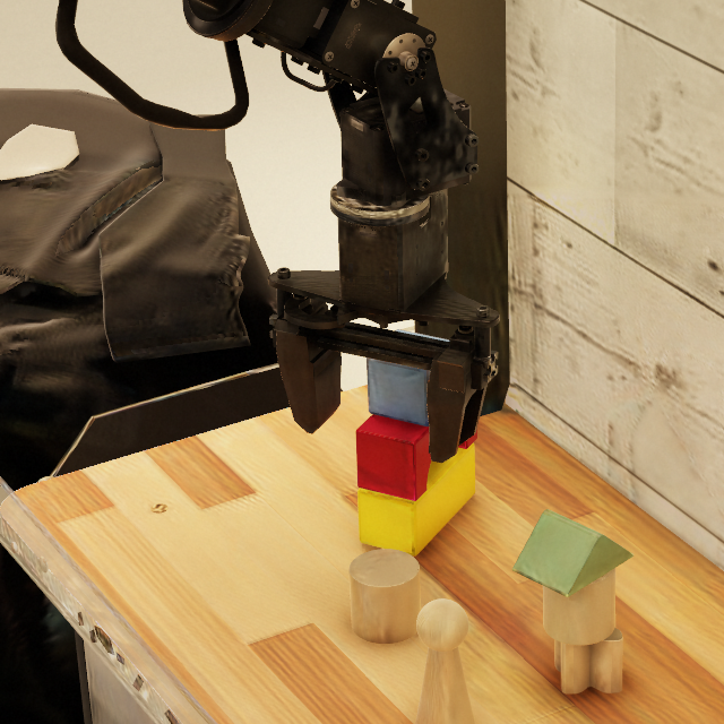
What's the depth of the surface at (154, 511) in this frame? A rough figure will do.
around 1.19 meters
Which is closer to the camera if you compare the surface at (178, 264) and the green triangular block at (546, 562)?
the green triangular block at (546, 562)
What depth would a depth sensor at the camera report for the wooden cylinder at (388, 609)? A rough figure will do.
around 1.08 meters
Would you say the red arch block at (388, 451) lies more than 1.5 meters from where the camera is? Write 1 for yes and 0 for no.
0
